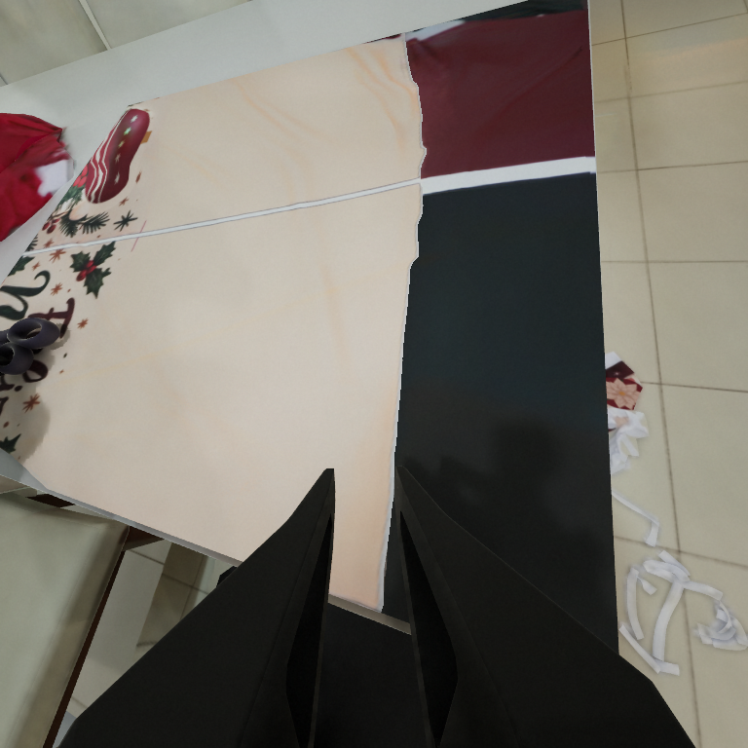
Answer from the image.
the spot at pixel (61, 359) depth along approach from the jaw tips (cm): 25.0
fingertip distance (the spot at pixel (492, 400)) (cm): 12.6
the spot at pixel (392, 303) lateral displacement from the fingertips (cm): 2.7 to the right
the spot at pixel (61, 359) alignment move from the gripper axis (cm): 34.7 to the left, 4.5 down
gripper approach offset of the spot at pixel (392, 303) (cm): 16.8
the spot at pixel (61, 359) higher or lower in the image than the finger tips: higher
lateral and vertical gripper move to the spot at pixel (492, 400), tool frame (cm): 8.9 to the right, 1.9 down
